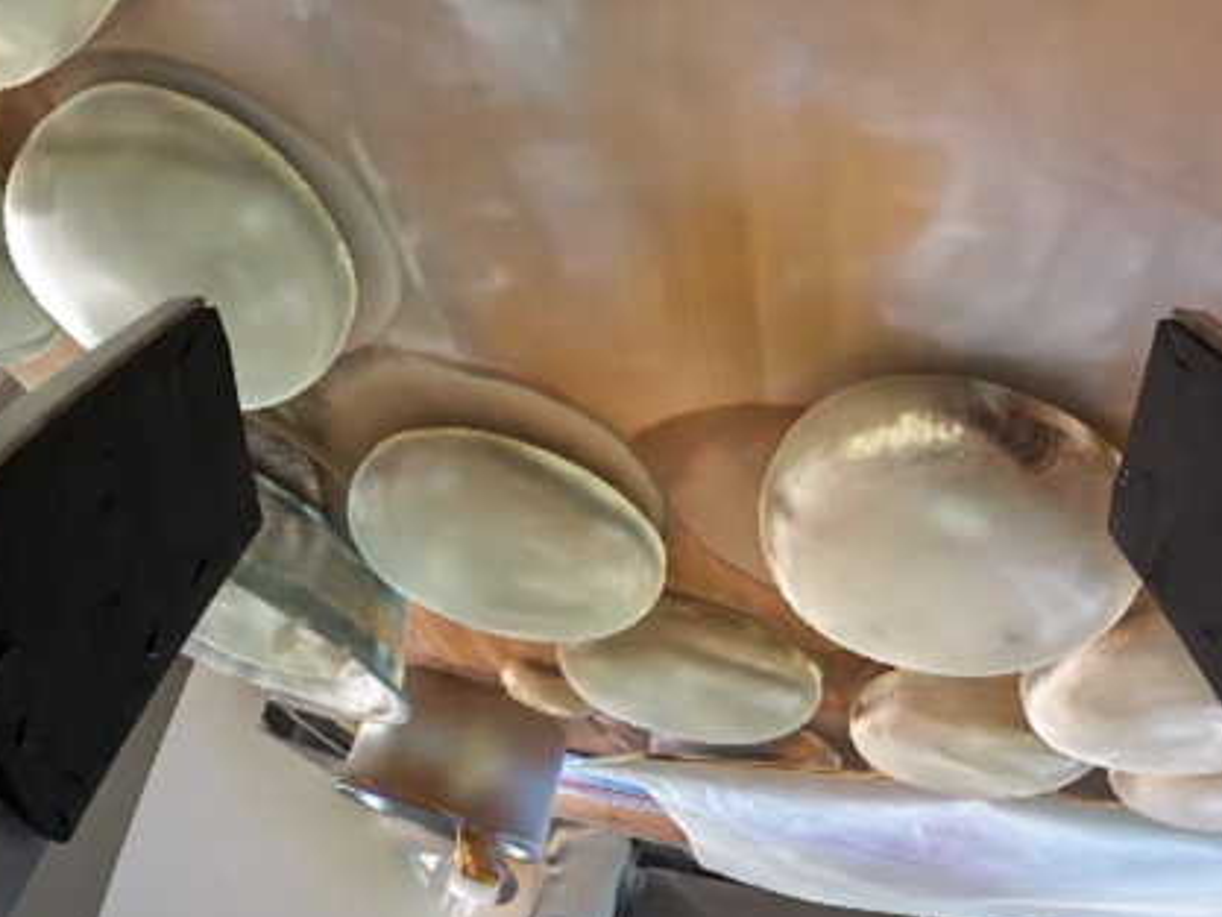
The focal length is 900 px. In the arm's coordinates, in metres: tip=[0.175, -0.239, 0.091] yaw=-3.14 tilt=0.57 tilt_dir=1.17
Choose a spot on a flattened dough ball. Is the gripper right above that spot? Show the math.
Flattened dough ball: pixel (130, 218)
Going straight down, the gripper lands at: (819, 11)
Error right in the picture ≈ -0.128 m
Error up in the picture ≈ -0.039 m
Picture right, in the arm's axes = (cos(yaw), sin(yaw)) = (cos(-3.14), sin(-3.14)) = (-1.000, -0.002)
Picture up, in the arm's axes = (-sin(yaw), cos(yaw)) = (0.002, -1.000)
Move = error right × picture right + error up × picture up = -0.128 × (-1.000, -0.002) + (-0.039) × (0.002, -1.000) = (0.128, 0.039) m
Goal = tip + move = (0.175, -0.239) + (0.128, 0.039) = (0.303, -0.200) m
Length of the move = √(0.128² + 0.039²) = 0.134 m
Lined up (within 0.02 m)? 0.134 ≥ 0.02, so no
